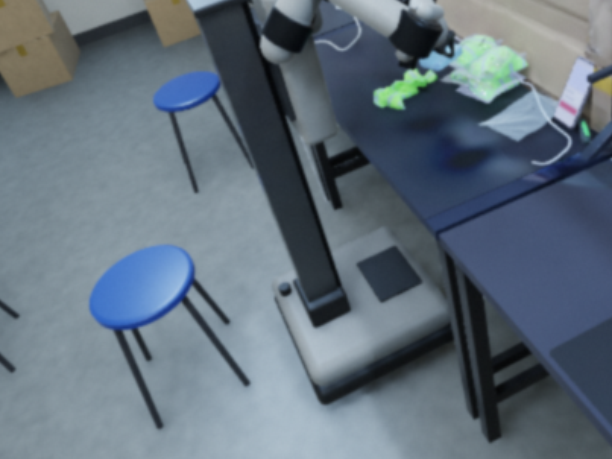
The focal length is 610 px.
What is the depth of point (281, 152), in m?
1.543
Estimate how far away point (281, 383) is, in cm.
198.6
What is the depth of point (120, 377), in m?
2.150
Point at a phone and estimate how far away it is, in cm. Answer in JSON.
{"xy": [565, 107], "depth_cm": 148.7}
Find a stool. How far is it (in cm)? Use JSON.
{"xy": [149, 288], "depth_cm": 179.5}
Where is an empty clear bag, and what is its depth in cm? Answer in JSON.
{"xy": [524, 120], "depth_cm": 152.6}
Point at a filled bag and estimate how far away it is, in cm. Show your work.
Location: (500, 69)
Edges: (466, 77), (519, 53)
Size in the image = sqrt((519 - 466)**2 + (77 - 53)**2) = 58 px
Physical size ~ 15.6 cm
Distance = focal length * physical size / size in the image = 610 * 15.6 / 58 = 164.1 cm
